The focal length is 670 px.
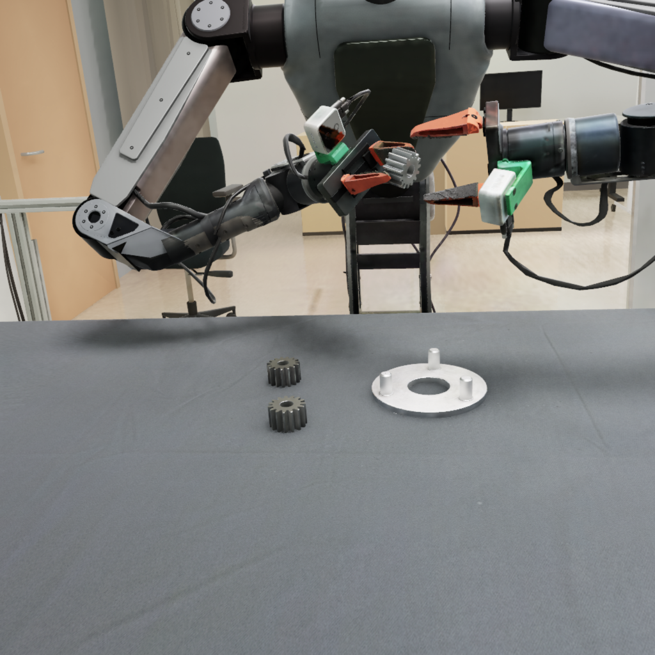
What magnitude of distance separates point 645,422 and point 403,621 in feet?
1.26

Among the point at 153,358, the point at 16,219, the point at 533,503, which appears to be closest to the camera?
the point at 533,503

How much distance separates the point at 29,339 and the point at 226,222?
1.317 ft

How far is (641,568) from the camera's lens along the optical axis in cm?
50.7

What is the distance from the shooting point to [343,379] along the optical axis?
0.86 meters

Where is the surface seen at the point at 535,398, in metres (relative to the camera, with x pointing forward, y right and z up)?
(0.781, 0.241, -0.082)

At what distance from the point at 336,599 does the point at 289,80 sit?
0.83 m

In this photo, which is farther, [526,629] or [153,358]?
[153,358]

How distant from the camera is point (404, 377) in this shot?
839 mm

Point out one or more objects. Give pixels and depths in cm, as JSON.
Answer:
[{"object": "silver carrier plate", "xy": [408, 404], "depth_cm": 76.8}, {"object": "planetary gear", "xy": [402, 178], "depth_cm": 76.6}]

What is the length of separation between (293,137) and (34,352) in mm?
516

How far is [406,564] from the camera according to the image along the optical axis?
0.53 m

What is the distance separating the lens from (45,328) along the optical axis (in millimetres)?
1131

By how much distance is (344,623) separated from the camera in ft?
1.56

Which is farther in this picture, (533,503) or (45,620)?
(533,503)

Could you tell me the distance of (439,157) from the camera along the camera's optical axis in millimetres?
1198

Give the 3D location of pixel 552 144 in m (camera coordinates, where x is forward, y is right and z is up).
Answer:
(0.687, 0.230, 0.186)

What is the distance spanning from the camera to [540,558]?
1.721 ft
